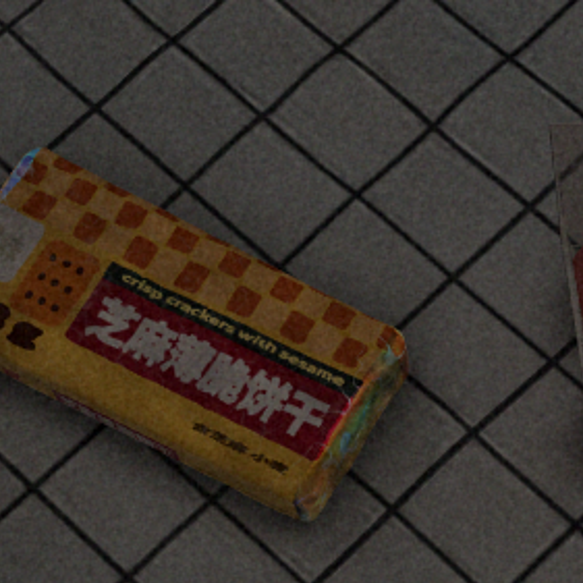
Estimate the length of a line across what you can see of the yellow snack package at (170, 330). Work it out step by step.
Physical size ≈ 7.4 cm
Opposite edges: (119, 431), (219, 238)
Apparent size = √((219 - 119)² + (431 - 238)²) = 217 px
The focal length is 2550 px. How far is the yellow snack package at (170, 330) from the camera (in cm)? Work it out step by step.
Distance = focal length × physical size / apparent size = 2550 × 7.4 / 217 = 87.0 cm
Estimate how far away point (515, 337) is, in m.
0.875
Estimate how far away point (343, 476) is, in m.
0.853
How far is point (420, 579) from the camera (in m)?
0.840
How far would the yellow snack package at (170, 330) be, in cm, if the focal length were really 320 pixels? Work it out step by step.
Distance = focal length × physical size / apparent size = 320 × 7.4 / 217 = 10.9 cm
